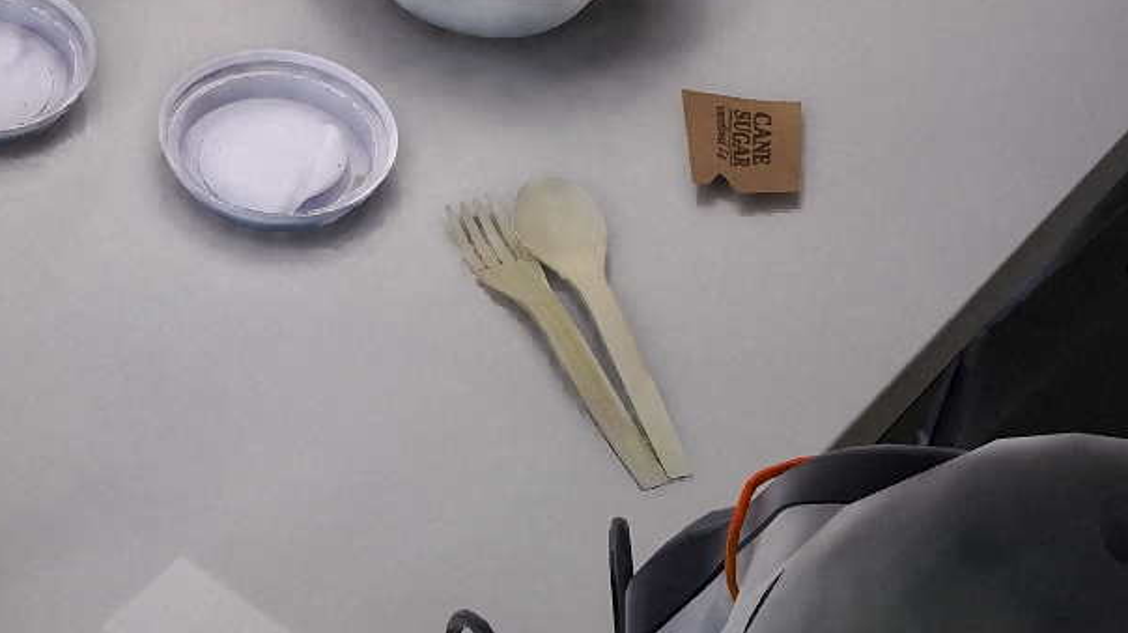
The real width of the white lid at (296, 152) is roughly 9 centimetres.
